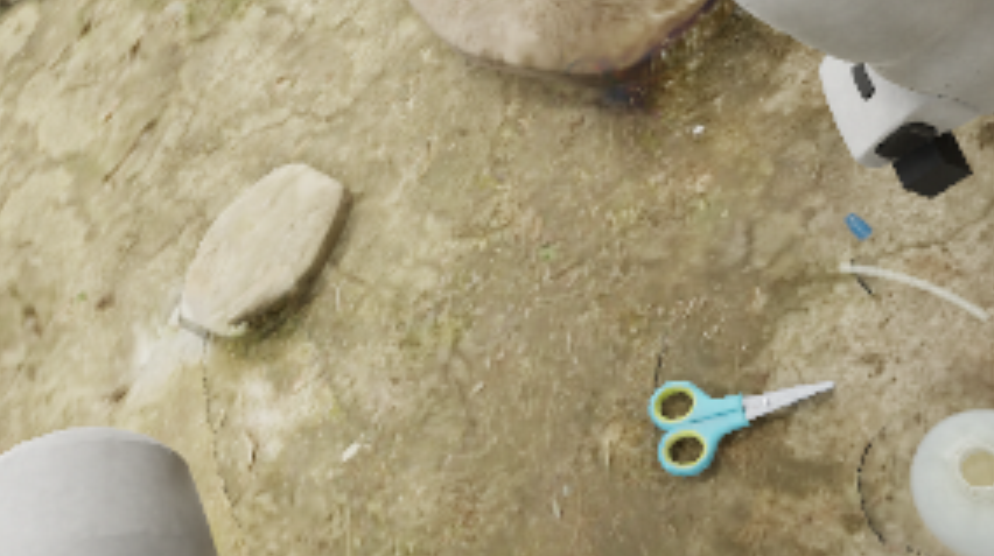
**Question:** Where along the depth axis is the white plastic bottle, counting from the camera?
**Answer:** 54.6 centimetres

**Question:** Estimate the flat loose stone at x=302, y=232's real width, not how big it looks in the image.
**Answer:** 16.0 centimetres

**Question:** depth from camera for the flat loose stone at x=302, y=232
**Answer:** 89.9 centimetres

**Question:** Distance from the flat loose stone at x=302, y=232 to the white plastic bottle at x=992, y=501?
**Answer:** 56.0 centimetres

